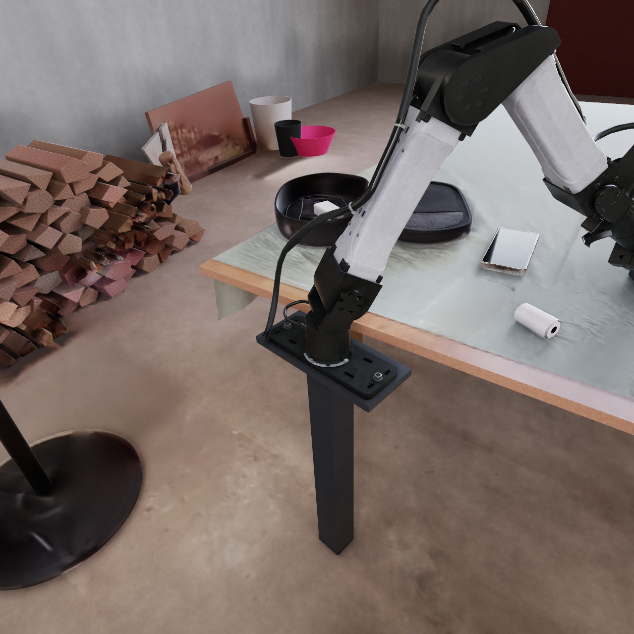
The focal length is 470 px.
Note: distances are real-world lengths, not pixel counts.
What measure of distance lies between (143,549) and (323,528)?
1.264ft

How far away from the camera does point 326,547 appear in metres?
0.978

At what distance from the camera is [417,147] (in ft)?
1.672

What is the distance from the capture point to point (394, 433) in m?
1.215

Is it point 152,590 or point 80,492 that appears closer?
point 152,590

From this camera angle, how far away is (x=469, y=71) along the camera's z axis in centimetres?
46.0

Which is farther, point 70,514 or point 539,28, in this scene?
point 70,514

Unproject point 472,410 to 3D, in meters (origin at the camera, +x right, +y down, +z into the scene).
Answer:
(0.417, 0.250, 1.265)

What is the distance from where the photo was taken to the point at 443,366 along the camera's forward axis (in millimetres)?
1410

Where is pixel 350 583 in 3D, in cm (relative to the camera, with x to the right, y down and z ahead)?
(6.5, 51.8, 91.7)

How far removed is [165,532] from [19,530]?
302 mm

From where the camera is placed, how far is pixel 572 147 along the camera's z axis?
555 mm

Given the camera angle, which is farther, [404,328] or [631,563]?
[631,563]

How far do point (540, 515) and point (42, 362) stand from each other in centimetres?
147.6

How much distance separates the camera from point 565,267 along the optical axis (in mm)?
868

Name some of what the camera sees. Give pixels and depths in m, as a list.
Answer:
- white paper roll [527,315]: 0.709 m
- smartphone [498,256]: 0.883 m

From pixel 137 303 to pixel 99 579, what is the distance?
3.410 ft

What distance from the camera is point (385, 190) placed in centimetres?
53.5
